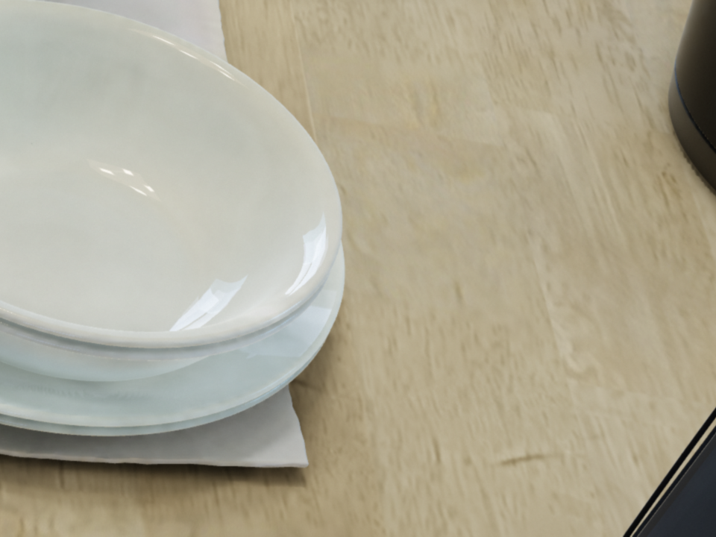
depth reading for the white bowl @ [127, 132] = 71.3 cm
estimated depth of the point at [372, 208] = 76.8 cm
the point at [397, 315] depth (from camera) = 73.2 cm
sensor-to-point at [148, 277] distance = 68.3 cm
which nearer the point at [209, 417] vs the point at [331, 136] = The point at [209, 417]
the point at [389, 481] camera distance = 67.6 cm
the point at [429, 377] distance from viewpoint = 71.5 cm
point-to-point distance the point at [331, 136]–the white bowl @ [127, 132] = 9.5 cm
